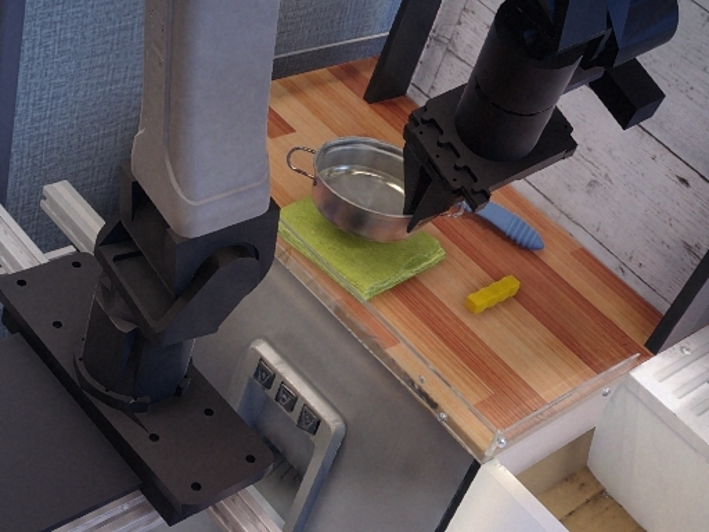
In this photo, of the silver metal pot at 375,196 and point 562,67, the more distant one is the silver metal pot at 375,196.
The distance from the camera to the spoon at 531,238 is 100.3 cm.
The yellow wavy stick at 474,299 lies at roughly 92.7 cm from the camera.
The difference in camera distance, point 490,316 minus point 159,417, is 20.1 cm.
